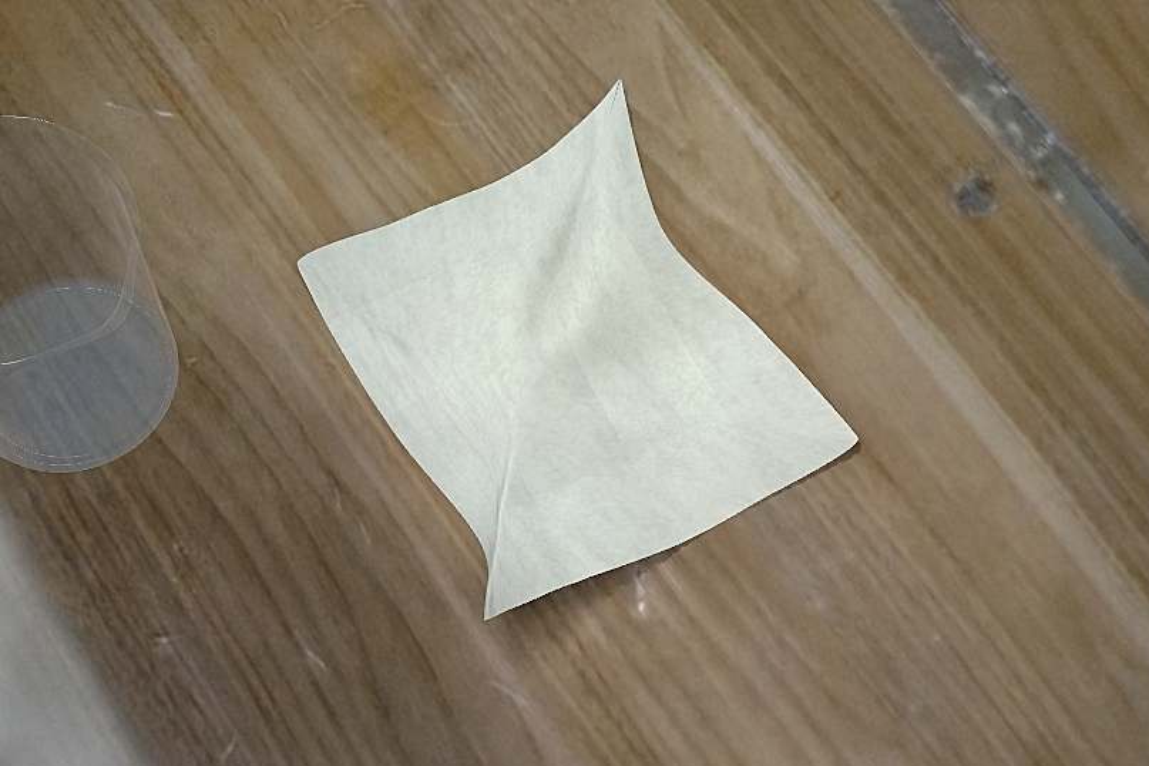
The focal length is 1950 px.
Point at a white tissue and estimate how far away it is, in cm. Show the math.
Location: (561, 292)
Endpoints: (407, 448), (706, 280)
Size in pixels = √((706 - 407)² + (448 - 280)²) = 343 px
Real size ≈ 11.4 cm
Depth = focal length · real size / size in pixels = 1950 · 11.4 / 343 = 64.8 cm
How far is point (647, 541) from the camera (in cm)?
61.4
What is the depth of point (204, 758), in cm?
58.2
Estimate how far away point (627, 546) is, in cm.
61.1
